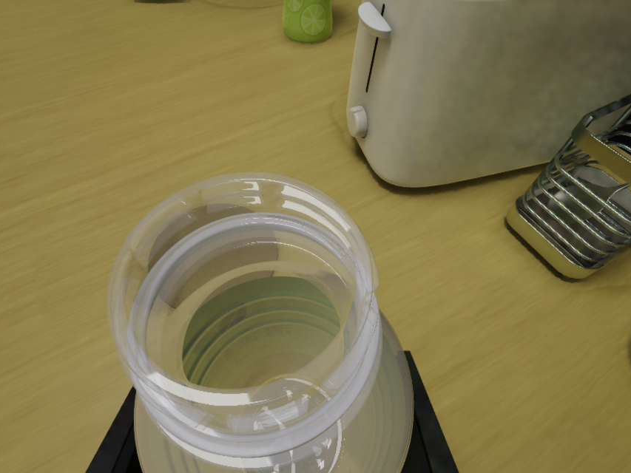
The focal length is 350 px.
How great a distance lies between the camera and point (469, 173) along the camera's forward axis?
30.2 cm

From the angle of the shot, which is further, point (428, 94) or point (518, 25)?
point (428, 94)

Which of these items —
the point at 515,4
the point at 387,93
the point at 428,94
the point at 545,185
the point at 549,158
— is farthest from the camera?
the point at 549,158

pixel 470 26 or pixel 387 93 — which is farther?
pixel 387 93

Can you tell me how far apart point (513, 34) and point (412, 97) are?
62 mm

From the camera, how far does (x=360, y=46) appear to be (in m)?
0.28

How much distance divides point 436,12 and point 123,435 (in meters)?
0.24

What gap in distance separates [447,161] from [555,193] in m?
0.10

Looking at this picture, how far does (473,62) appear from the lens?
0.21 meters

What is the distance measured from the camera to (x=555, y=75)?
0.24 m

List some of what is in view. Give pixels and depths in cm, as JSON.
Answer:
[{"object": "metal wire holder", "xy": [547, 235], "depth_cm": 28.7}]

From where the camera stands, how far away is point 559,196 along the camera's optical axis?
11.62 inches

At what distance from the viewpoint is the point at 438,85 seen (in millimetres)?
225

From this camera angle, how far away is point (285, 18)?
440 mm

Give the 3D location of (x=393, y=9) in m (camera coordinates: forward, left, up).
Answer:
(0.223, -0.050, 0.144)

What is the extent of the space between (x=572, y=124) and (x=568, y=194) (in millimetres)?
84

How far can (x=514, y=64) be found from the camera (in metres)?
0.22

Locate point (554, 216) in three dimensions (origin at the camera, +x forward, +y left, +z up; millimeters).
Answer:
(256, -172, 15)
